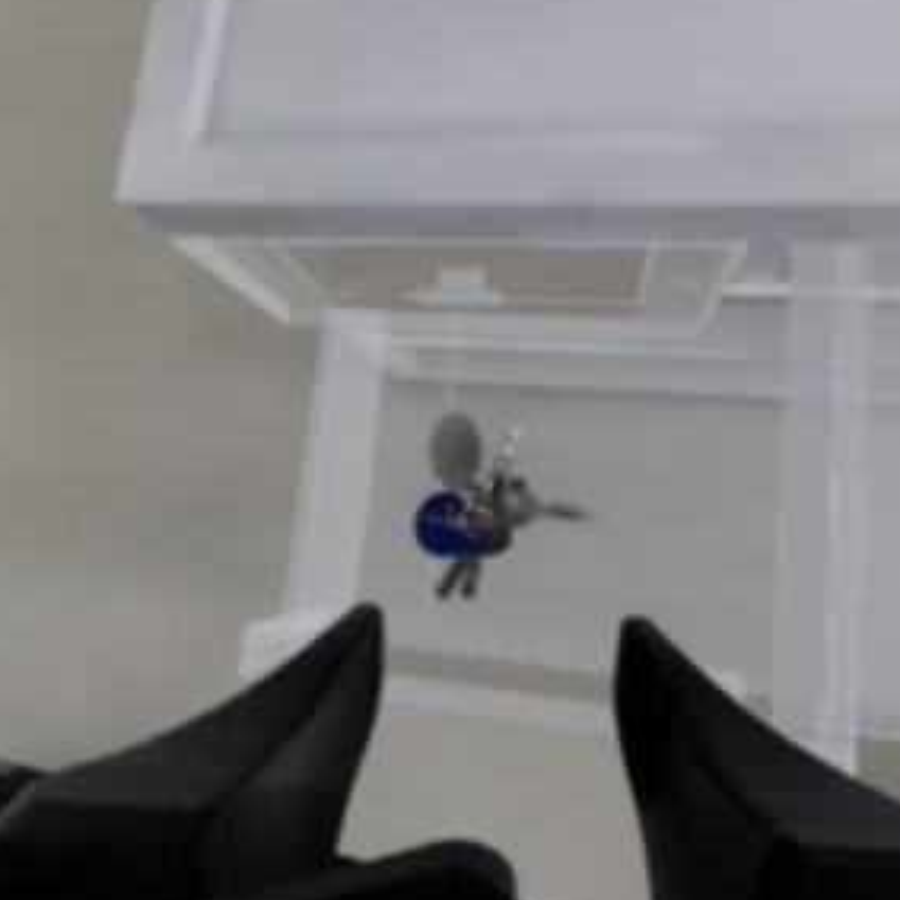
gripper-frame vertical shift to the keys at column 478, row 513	Down by 1.1 inches
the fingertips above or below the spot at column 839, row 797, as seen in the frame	Above
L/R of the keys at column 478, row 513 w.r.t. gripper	Left
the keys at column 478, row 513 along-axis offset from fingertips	5.5 inches
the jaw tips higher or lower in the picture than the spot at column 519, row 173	Lower
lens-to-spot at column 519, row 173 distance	5.6 inches
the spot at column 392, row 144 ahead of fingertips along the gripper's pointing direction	2.3 inches
